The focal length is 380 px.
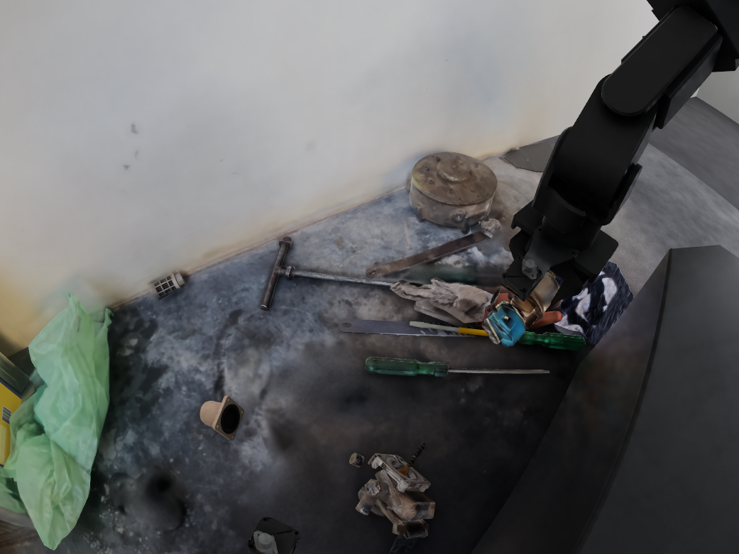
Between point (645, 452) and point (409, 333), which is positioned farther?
point (409, 333)

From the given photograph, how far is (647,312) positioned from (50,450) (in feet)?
2.075

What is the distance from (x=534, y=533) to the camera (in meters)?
0.189

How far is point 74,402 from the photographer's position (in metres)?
0.335

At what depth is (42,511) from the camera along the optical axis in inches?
9.84

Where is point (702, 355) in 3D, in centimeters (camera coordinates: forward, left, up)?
(18.7, -23.1, -5.9)

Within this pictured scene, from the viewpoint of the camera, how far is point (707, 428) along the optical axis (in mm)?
154

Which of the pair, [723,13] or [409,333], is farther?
[409,333]

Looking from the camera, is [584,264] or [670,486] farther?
[584,264]

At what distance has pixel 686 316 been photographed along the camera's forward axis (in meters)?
0.210

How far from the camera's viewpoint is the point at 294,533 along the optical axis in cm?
19.6

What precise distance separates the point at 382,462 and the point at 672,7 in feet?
1.745

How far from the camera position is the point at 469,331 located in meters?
0.488

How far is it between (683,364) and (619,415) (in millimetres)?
58

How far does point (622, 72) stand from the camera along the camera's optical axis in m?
0.226

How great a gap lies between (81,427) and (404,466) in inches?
14.87

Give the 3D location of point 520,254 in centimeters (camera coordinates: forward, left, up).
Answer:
(36.3, -15.4, 2.2)

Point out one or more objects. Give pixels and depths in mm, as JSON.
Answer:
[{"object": "grey metal saw blade", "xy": [383, 325], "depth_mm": 504}, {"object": "green screwdriver", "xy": [547, 339], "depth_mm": 466}, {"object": "round metal housing", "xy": [463, 201], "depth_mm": 585}, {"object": "green plastic bag", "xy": [43, 475], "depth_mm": 278}]
